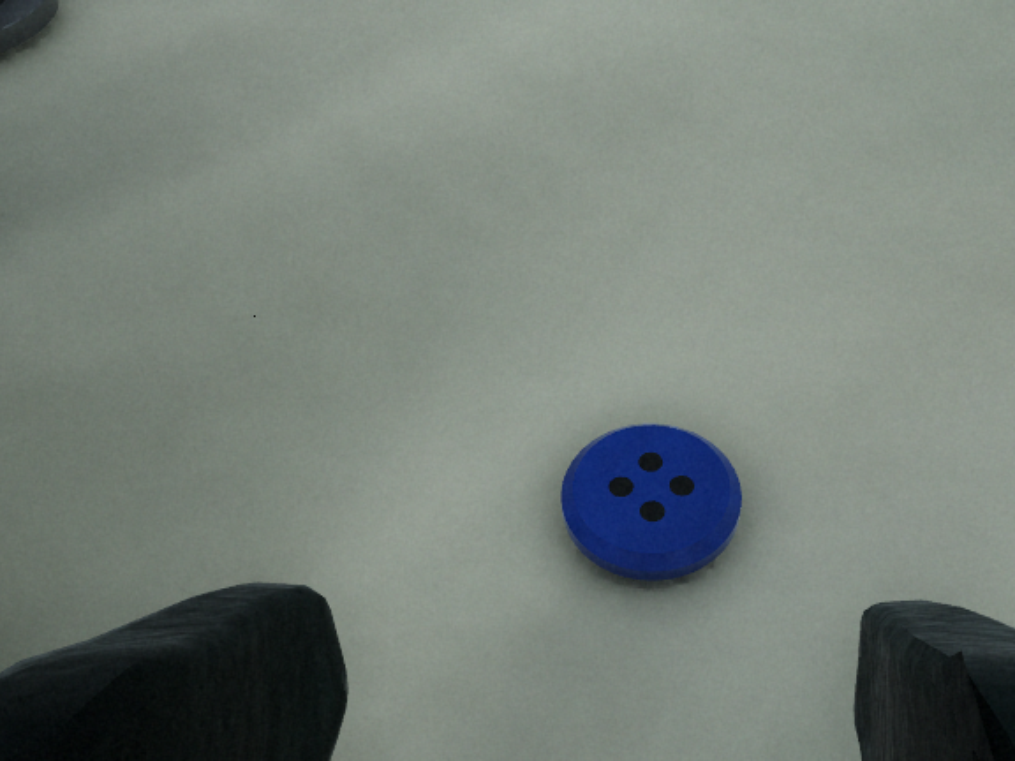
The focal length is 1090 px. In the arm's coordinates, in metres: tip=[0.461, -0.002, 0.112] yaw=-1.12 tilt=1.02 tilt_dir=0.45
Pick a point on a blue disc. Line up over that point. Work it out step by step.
Blue disc: pixel (647, 483)
Where the gripper would land: below the picture
Offset right in the picture ~ 0.004 m
Offset up in the picture ~ 0.039 m
Picture right, in the arm's axes = (cos(yaw), sin(yaw)) = (cos(-1.12), sin(-1.12)) = (0.436, -0.900)
Picture up, in the arm's axes = (-sin(yaw), cos(yaw)) = (0.900, 0.436)
Move = offset right * picture right + offset up * picture up = 0.004 * (0.436, -0.900) + 0.039 * (0.900, 0.436) = (0.037, 0.013) m
Target = tip + move = (0.461, -0.002) + (0.037, 0.013) = (0.498, 0.011) m
Length of the move = sqrt(0.037**2 + 0.013**2) = 0.039 m
Lined up before moving (within 0.02 m)? 0.039 >= 0.02, so no
